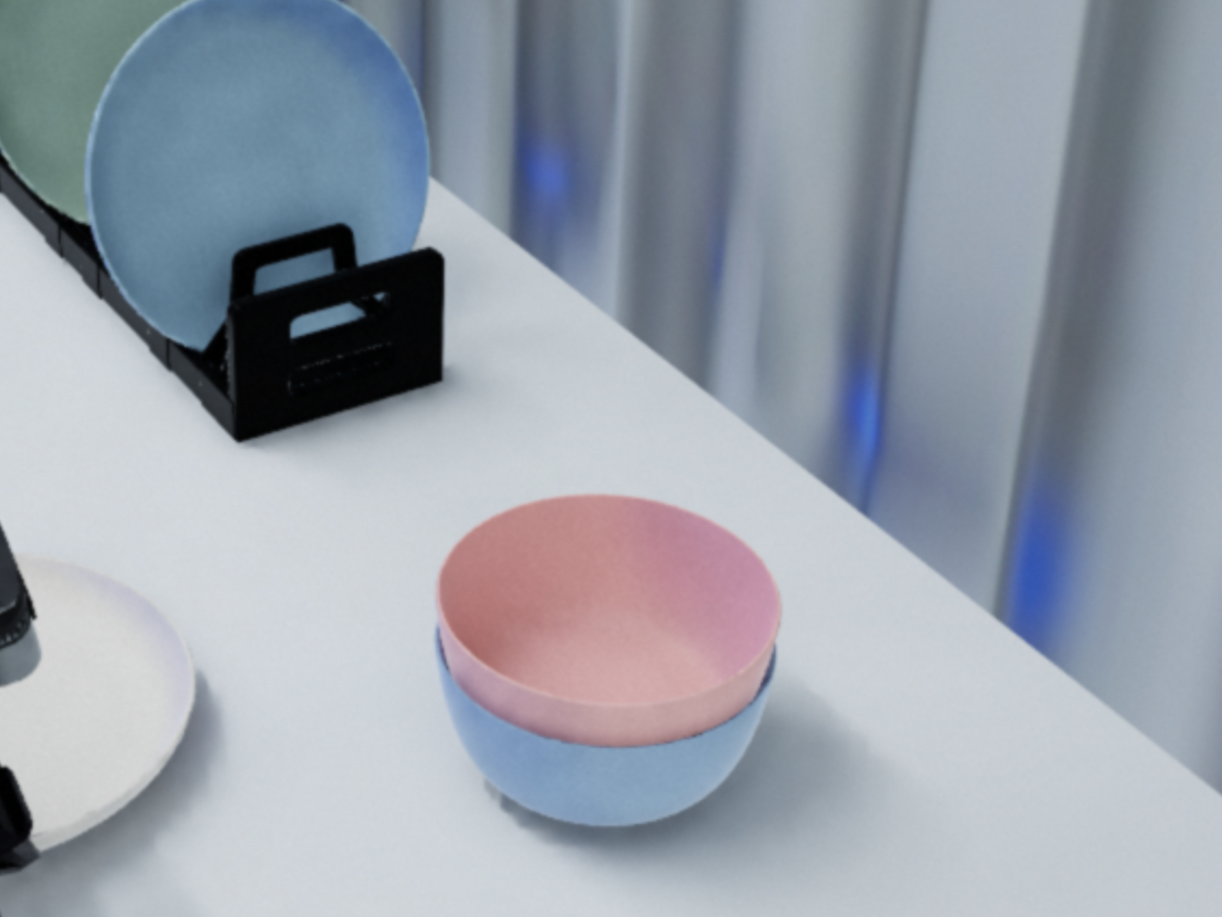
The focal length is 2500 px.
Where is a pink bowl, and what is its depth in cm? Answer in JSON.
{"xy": [664, 605], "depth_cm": 108.4}
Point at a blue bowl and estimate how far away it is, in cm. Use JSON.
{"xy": [627, 801], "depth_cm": 99.1}
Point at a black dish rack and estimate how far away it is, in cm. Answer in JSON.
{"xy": [267, 399], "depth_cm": 126.7}
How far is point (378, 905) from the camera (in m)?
0.986
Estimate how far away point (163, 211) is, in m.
1.307
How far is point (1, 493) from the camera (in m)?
1.235
